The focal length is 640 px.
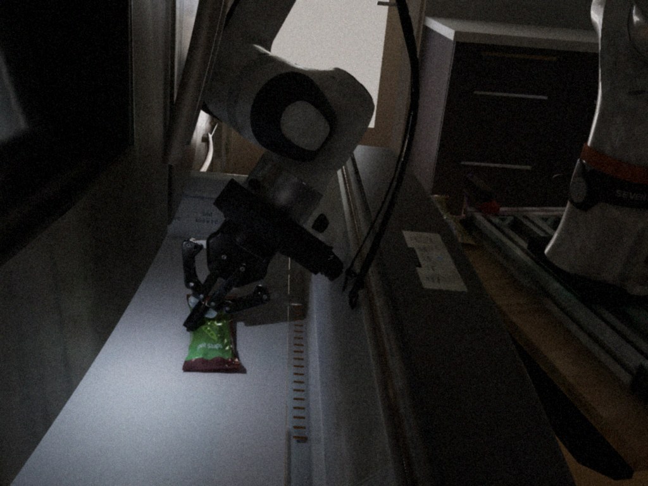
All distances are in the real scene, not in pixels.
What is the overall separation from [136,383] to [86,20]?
0.400 metres

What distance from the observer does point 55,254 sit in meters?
0.376

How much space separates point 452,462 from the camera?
42.2cm

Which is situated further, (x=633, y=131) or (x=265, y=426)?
(x=633, y=131)

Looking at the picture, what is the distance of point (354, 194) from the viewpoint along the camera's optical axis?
36.19 inches

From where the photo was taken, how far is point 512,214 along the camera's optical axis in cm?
111.1

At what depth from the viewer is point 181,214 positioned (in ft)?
3.446

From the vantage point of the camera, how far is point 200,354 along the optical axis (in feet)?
2.455

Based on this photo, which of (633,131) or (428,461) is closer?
(428,461)

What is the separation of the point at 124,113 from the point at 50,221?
15.2 cm

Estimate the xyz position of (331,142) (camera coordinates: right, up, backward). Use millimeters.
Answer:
(9, 115, -735)

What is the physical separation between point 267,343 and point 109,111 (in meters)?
0.401

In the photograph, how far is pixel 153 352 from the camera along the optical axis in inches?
29.83

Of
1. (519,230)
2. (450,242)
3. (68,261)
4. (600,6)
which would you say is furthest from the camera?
(519,230)

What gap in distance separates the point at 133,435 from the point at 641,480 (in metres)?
1.464

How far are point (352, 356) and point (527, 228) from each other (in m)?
0.576

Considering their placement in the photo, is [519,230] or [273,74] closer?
[273,74]

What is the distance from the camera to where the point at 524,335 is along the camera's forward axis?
32.25 inches

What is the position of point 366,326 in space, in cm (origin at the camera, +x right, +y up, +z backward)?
(4.0, -8.0, -61.6)

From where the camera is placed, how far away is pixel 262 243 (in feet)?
2.483

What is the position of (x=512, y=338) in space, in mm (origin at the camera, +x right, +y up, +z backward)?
(251, -127, -855)

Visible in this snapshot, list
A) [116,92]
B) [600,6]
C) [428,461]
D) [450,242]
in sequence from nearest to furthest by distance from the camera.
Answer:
1. [428,461]
2. [116,92]
3. [450,242]
4. [600,6]

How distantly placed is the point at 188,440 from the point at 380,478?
0.821ft
